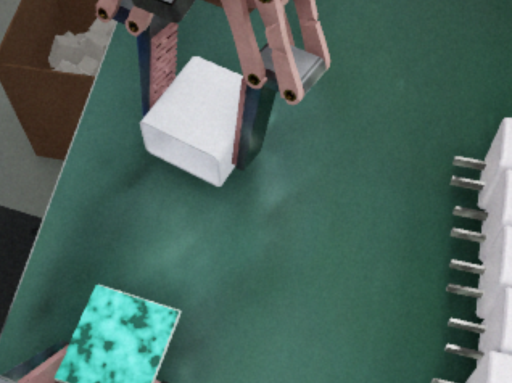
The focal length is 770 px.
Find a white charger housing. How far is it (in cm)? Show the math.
Pixel: (179, 131)
Edge pixels: (177, 165), (225, 69)
Size in pixels = sqrt((225 - 177)^2 + (165 - 69)^2) = 107 px
Physical size ≈ 5.7 cm
Distance from the camera = focal length * physical size / size in pixels = 770 * 5.7 / 107 = 41.0 cm
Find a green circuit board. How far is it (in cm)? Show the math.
Pixel: (121, 324)
Edge pixels: (75, 329), (160, 362)
Size in pixels = sqrt((160 - 75)^2 + (362 - 329)^2) = 91 px
Physical size ≈ 4.2 cm
Distance from the camera = focal length * physical size / size in pixels = 770 * 4.2 / 91 = 35.5 cm
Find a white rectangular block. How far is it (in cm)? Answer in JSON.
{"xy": [506, 322], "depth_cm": 31.4}
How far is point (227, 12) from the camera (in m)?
0.33
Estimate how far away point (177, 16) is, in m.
0.30
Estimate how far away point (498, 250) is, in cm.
34.1
